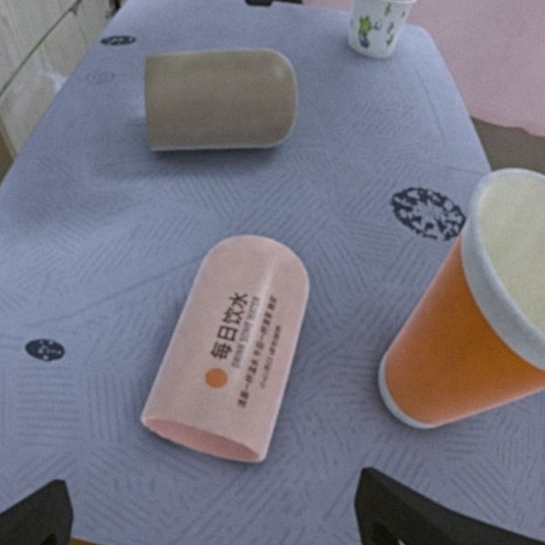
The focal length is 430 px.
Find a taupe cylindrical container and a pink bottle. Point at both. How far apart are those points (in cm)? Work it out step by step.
Taupe cylindrical container: at (215, 105), depth ~ 27.8 cm
Pink bottle: at (202, 394), depth ~ 17.3 cm
Offset in the image plane ~ 16.2 cm
Depth offset = 27.8 - 17.3 = 10.5 cm
Distance = sqrt(offset in the image plane**2 + depth offset**2) = sqrt(16.2**2 + 10.5**2) = 19.3 cm
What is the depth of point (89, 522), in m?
0.193
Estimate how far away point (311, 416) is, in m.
0.228
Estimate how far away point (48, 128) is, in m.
0.349
